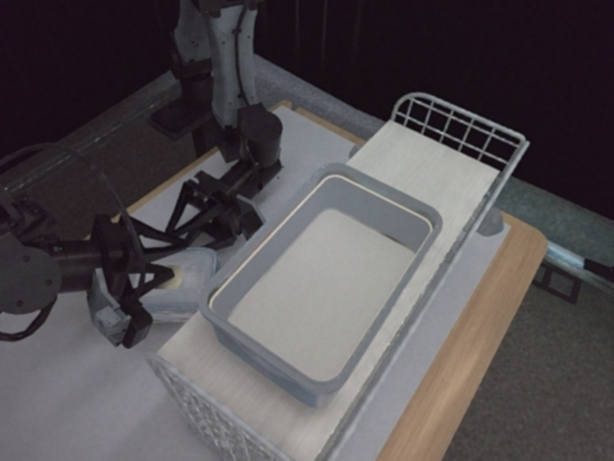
**Question:** i need the depth for the rectangular container at (x=317, y=275)
**Answer:** 0.400 meters.

**Question:** Say the depth of the surface at (x=20, y=109).
**Answer:** 1.468 meters.

**Question:** How far apart are the surface at (x=288, y=443) and the rectangular container at (x=317, y=275) in real space, point to point?
**Answer:** 0.144 meters.

**Question:** Next, the distance between the surface at (x=382, y=363) and the surface at (x=606, y=232).
**Answer:** 1.330 meters.

**Question:** camera to the surface at (x=288, y=443) longer than camera to the surface at (x=389, y=160)? Reply YES or NO.
**Answer:** NO.

